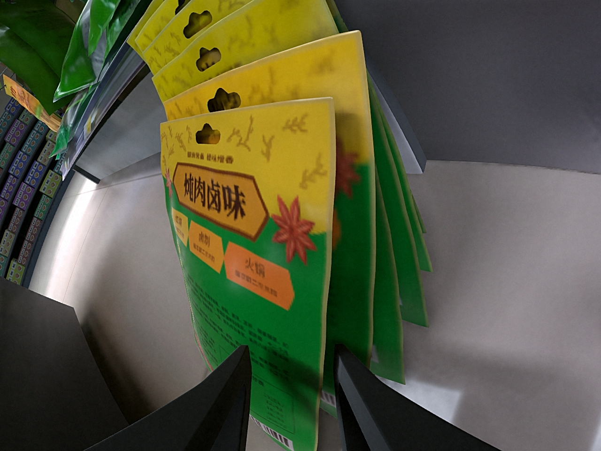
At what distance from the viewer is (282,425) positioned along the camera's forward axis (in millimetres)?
119

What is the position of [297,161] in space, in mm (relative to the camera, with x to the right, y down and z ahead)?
(-1, -16, 75)

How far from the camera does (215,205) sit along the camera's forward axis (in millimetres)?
112

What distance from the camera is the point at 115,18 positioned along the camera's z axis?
0.207 meters

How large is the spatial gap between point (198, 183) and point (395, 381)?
0.444ft

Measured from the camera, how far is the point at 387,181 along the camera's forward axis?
9.4cm

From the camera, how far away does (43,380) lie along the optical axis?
17.8 centimetres

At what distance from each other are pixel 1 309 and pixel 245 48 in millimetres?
453

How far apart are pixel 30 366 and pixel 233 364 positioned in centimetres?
29.3

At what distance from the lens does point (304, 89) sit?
0.074 metres

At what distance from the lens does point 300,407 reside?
4.14 inches

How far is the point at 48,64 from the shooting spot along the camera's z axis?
1.249 ft

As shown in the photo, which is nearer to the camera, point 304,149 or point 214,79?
point 304,149

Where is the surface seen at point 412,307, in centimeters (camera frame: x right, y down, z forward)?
(5.5, 4.0, 13.2)

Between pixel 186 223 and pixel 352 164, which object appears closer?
pixel 352 164

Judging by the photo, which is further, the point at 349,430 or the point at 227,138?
the point at 227,138

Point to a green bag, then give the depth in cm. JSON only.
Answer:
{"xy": [104, 17], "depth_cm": 21.5}

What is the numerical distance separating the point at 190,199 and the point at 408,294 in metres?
0.110
